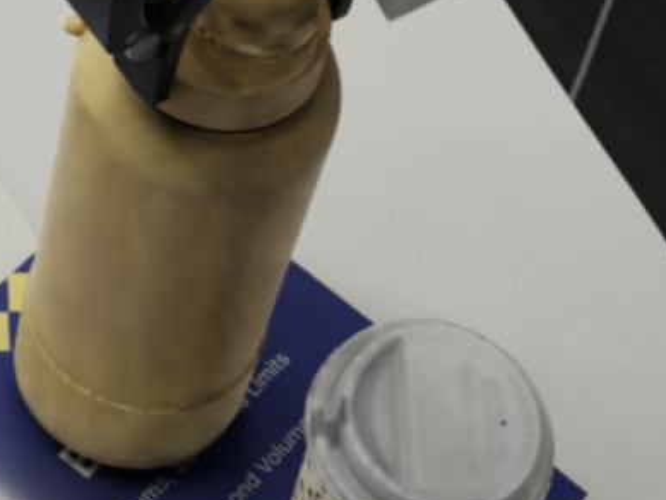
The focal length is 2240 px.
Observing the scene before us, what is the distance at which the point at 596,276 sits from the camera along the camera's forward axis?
104.6cm

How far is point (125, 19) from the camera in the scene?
0.63 metres

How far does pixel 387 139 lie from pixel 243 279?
0.989 feet

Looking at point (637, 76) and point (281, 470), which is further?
point (637, 76)

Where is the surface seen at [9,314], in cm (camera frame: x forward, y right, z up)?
(91.6, -13.2, -2.6)

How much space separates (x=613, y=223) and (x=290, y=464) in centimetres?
24.0

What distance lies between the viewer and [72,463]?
886 mm

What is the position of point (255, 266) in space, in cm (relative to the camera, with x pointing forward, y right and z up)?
(76.9, -2.6, -0.6)

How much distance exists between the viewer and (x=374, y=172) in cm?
105.0

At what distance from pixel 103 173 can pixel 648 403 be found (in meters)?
0.37

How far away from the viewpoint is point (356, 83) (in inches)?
42.34

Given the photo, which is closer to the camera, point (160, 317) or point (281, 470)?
point (160, 317)

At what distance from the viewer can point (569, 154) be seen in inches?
42.55

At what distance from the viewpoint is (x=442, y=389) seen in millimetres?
787

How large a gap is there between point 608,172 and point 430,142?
89 mm

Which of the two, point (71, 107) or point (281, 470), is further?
point (281, 470)

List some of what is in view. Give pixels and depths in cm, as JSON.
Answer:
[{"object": "tan bottle", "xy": [185, 291], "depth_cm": 76.8}]

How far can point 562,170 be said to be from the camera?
42.32 inches
